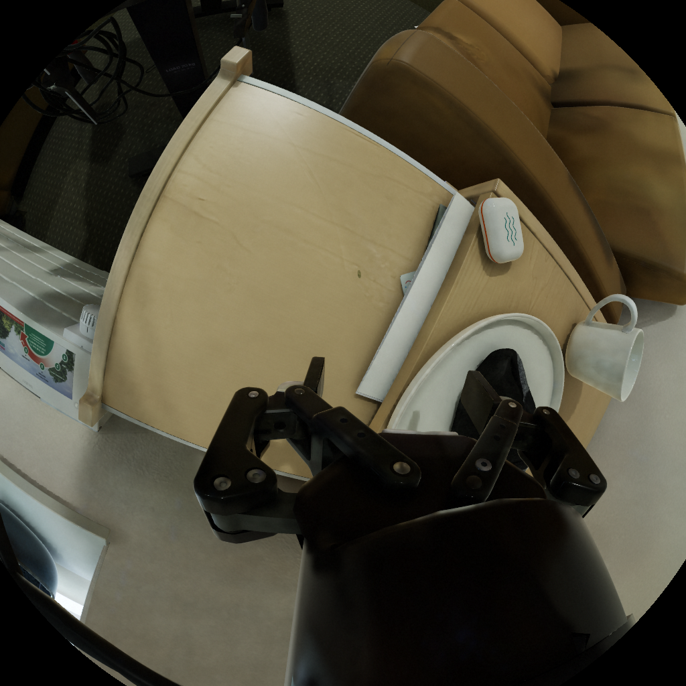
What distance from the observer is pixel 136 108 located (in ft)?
1.824

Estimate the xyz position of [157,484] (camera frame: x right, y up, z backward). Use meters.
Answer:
(-0.247, -0.189, -0.282)

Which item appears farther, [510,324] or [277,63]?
[277,63]

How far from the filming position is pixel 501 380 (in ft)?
0.672

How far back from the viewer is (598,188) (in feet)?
1.264

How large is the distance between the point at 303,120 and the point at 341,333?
0.197 metres

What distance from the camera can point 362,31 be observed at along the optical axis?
652 mm

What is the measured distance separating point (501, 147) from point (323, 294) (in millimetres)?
284

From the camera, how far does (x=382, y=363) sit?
0.827 ft

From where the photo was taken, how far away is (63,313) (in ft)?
0.940

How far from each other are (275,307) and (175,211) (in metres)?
0.120

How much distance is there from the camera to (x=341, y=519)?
6.1 centimetres

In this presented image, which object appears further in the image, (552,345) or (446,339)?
(552,345)

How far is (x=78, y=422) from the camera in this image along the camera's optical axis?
271 millimetres

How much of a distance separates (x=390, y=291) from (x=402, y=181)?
0.104m

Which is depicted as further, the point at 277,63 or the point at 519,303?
the point at 277,63

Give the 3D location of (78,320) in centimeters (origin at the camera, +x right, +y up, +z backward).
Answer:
(-41.7, 3.5, -30.0)
